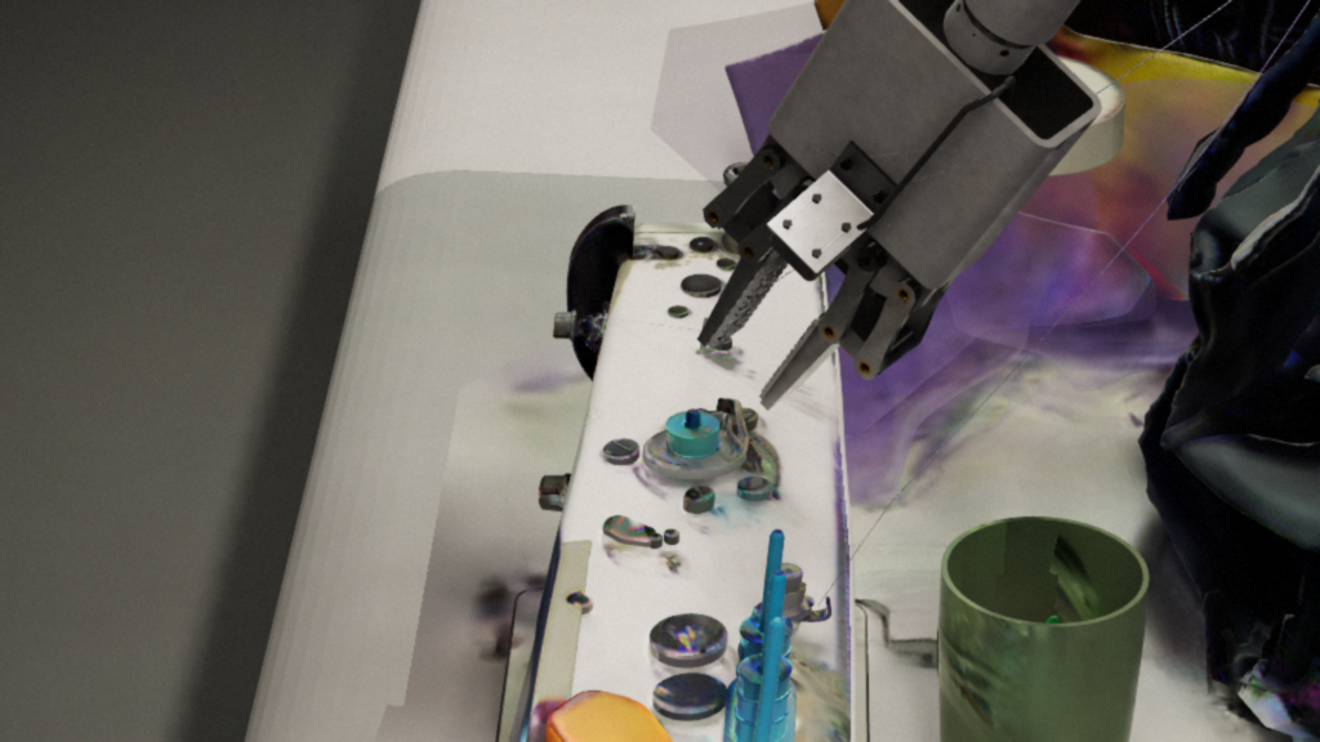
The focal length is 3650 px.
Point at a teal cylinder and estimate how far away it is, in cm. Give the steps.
Pixel: (709, 437)
Edges: (667, 434), (718, 434)
Size in the image = 718 - 667 = 51 px
Actual size: about 2.2 cm
Depth = focal length * actual size / size in the image = 3650 * 2.2 / 51 = 157.5 cm
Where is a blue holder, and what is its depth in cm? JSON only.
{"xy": [768, 611], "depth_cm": 132.6}
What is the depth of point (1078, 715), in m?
1.591
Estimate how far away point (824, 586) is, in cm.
146.5
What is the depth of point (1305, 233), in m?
1.754
